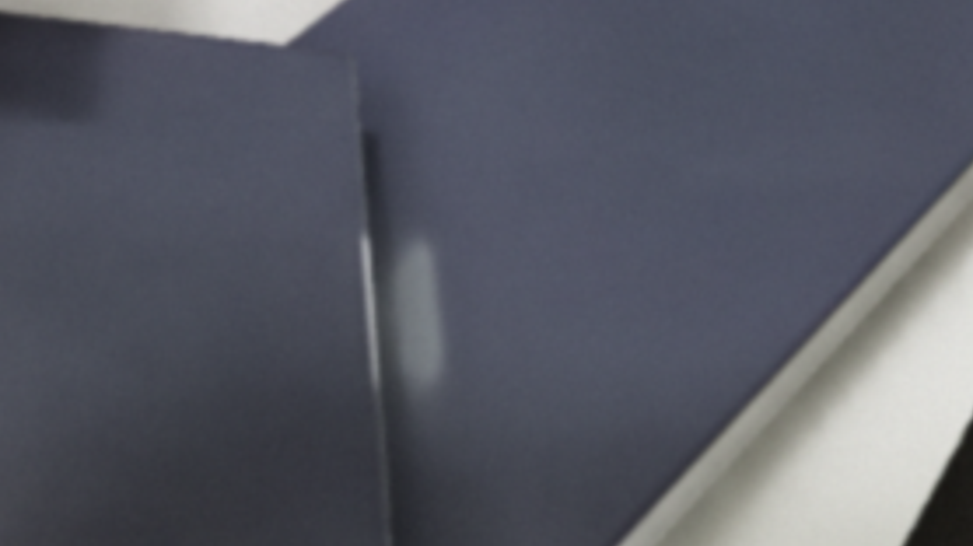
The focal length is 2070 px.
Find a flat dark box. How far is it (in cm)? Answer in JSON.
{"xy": [656, 85], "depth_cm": 32.9}
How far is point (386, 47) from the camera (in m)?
0.325
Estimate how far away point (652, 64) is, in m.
0.331
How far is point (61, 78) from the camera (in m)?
0.284
